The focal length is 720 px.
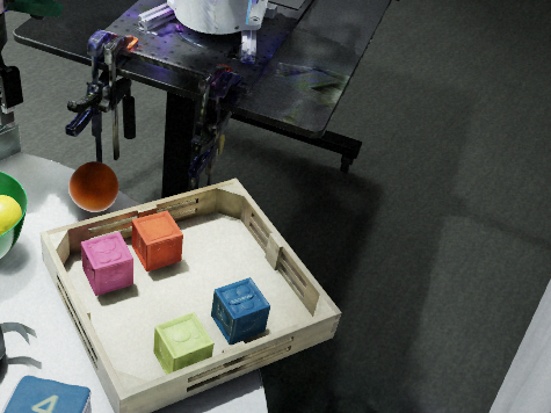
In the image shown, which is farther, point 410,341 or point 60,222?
point 410,341

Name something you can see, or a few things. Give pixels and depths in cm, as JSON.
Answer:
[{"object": "orange block", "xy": [164, 246], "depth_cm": 97.3}, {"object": "blue block", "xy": [230, 314], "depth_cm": 88.4}, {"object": "orange ball", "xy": [95, 176], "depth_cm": 102.0}]

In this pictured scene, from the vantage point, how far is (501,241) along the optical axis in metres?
2.289

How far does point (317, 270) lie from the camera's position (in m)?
2.072

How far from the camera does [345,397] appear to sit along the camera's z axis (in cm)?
176.7

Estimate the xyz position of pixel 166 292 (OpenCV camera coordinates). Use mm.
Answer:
(-147, 116, 962)

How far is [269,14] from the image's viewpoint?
1.441m

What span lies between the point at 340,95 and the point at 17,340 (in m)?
0.708

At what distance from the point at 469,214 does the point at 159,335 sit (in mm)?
1700

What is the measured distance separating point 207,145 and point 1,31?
380mm

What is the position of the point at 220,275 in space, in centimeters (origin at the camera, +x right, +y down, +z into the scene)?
(-7.6, 9.6, 100.0)

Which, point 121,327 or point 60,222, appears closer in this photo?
point 121,327

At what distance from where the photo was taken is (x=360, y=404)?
1.759 m

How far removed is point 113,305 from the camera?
0.933 metres

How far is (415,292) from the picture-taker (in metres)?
2.066

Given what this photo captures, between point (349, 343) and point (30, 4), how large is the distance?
1.240 m

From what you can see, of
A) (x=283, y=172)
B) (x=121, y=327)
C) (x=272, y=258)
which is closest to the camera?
(x=121, y=327)

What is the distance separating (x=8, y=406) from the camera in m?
0.725
